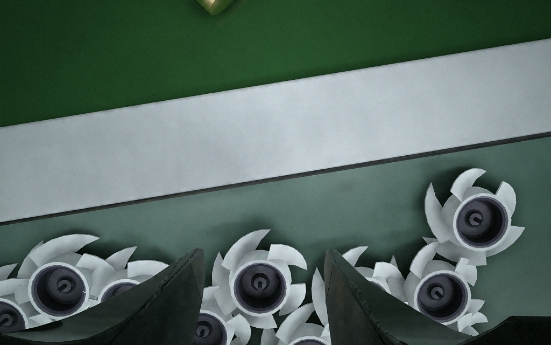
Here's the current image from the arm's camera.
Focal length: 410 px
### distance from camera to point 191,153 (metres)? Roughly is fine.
0.18 m.

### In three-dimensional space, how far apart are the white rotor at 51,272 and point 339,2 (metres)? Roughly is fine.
0.17 m.

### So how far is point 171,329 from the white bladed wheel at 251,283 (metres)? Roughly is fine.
0.08 m.

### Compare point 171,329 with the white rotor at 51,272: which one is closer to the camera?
Point 171,329.

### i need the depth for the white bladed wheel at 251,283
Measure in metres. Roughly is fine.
0.18 m.

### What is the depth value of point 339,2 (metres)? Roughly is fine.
0.18 m.

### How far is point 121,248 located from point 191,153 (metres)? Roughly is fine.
0.05 m.

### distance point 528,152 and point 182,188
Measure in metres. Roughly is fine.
0.16 m.

